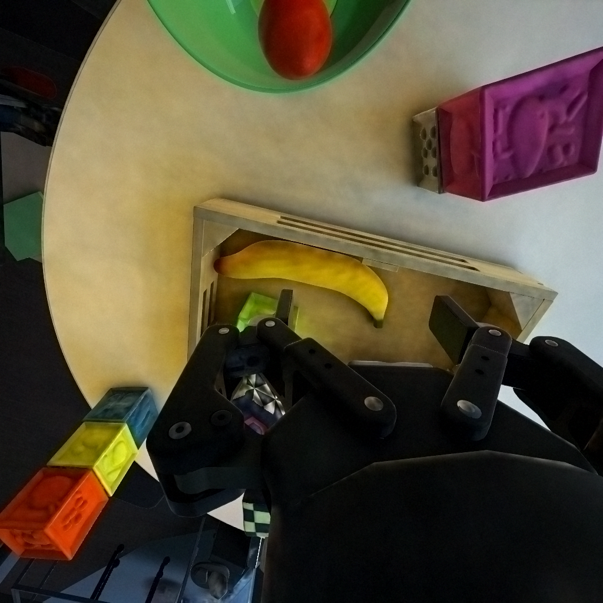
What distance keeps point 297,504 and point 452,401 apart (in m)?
0.050

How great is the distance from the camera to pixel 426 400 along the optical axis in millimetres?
86

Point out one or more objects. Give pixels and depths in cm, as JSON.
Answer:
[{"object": "grey cube", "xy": [427, 135], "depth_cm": 21.1}, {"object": "orange red cube", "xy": [75, 504], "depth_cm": 27.2}, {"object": "yellow cube", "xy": [88, 448], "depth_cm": 30.8}, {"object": "purple cube", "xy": [482, 145], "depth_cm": 14.0}, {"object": "banana", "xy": [293, 262], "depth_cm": 24.6}]

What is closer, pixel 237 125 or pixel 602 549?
pixel 602 549

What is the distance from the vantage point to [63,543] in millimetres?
257

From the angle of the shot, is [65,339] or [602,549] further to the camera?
[65,339]

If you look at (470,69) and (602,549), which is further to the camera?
(470,69)

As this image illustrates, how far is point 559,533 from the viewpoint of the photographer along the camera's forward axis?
0.107 ft

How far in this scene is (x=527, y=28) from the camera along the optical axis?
19.8 cm

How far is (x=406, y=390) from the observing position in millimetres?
90

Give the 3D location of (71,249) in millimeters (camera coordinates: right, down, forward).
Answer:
(-241, -55, 296)

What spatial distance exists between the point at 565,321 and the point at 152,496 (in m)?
2.013

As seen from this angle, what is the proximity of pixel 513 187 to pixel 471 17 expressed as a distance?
148 millimetres

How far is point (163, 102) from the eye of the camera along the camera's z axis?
232mm

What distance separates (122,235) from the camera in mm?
286

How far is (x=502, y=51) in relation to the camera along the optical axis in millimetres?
205

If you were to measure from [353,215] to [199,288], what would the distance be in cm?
15.5

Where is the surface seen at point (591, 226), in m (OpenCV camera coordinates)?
(0.262, -0.068, 0.255)
